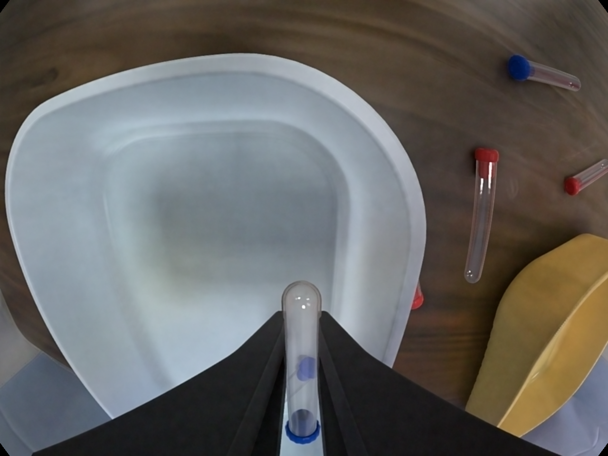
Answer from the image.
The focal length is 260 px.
(1) depth of pixel column 346, row 76
Use a full sentence.
Solution: In this image, the depth of pixel column 346, row 76 is roughly 10.4 cm.
(2) What is the true 3D distance from the red capped test tube @ column 482, row 222 to pixel column 346, row 76? Use a full sentence.
Solution: The segment joining the red capped test tube @ column 482, row 222 and pixel column 346, row 76 has a length of 10.5 cm.
(3) camera to pixel column 195, row 155 longer than camera to pixel column 325, row 295?
Solution: no
